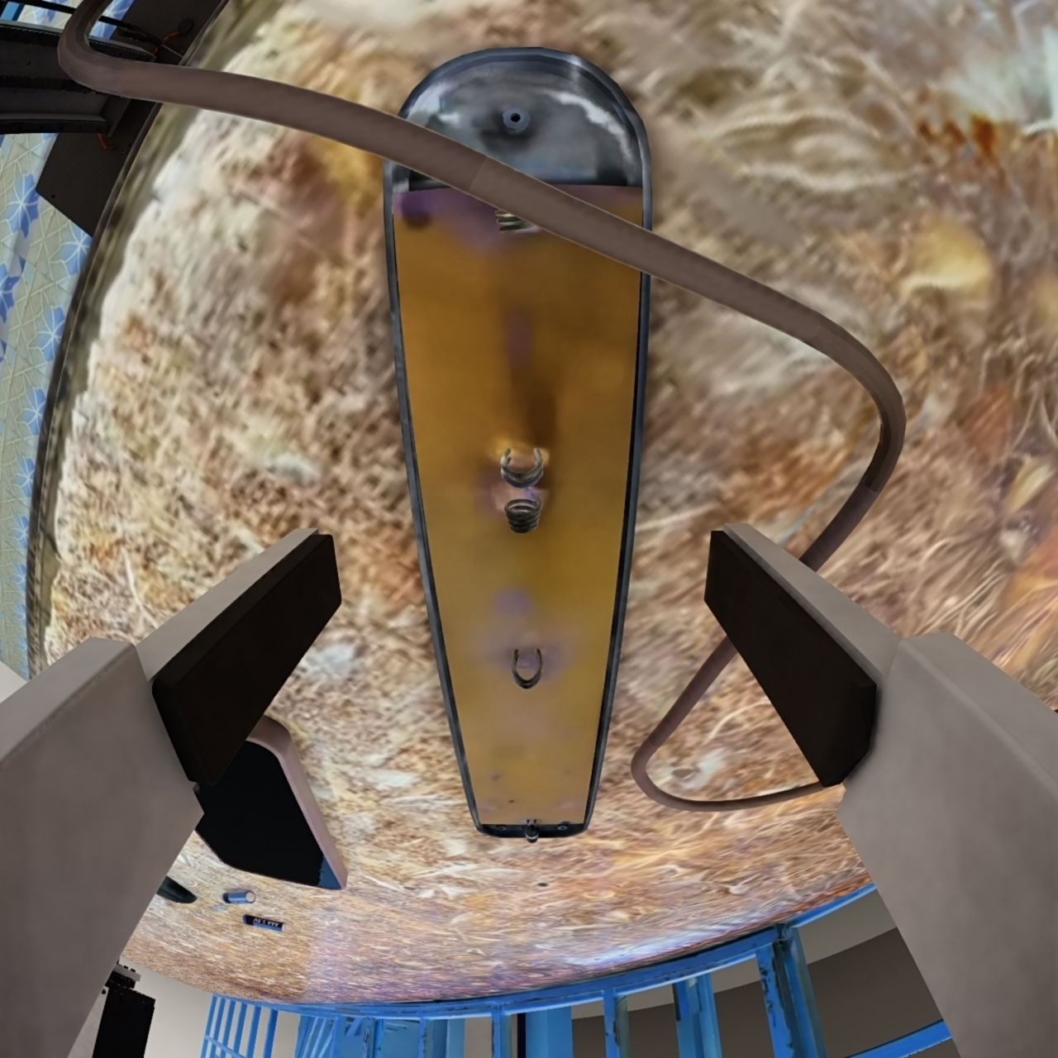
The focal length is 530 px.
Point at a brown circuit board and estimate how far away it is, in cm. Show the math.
Location: (493, 469)
Edge pixels: (425, 520), (624, 504)
Size in the image = √((624 − 425)² + (520 − 504)²) = 200 px
Actual size ≈ 4.0 cm
Distance from the camera = focal length × actual size / size in the image = 530 × 4.0 / 200 = 10.6 cm
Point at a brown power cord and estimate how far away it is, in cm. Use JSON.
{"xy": [382, 136], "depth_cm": 3.9}
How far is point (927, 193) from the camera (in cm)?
7.1
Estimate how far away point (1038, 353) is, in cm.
8.7
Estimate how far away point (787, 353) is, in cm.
9.3
